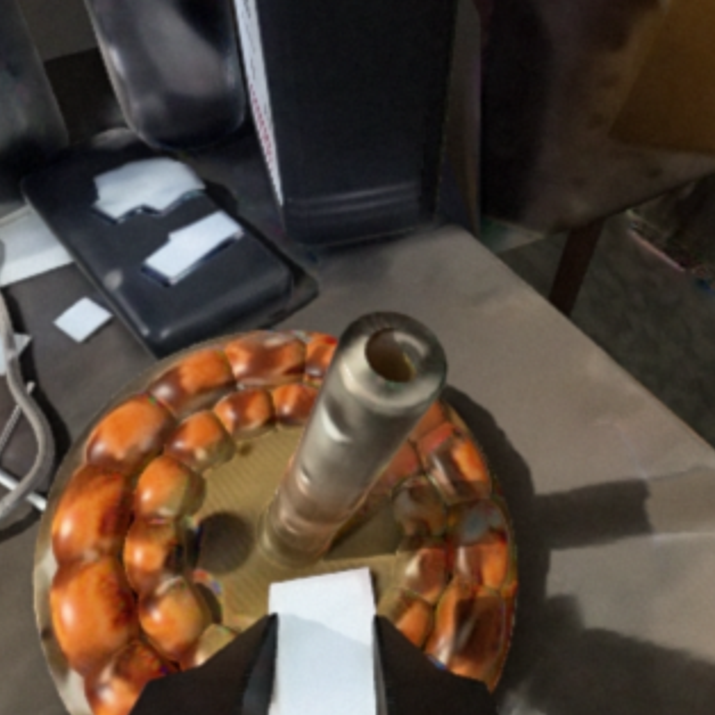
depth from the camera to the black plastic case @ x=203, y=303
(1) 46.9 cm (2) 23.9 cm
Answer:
(2) 23.9 cm
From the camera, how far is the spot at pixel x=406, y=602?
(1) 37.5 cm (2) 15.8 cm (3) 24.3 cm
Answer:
(2) 15.8 cm
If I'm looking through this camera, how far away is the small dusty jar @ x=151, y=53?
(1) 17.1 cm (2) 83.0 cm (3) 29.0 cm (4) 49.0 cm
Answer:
(3) 29.0 cm
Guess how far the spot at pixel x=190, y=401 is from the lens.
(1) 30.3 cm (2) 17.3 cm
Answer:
(2) 17.3 cm
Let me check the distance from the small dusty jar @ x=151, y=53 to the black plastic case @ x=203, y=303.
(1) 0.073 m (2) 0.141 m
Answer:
(2) 0.141 m
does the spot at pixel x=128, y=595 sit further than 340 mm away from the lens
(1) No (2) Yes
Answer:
(1) No
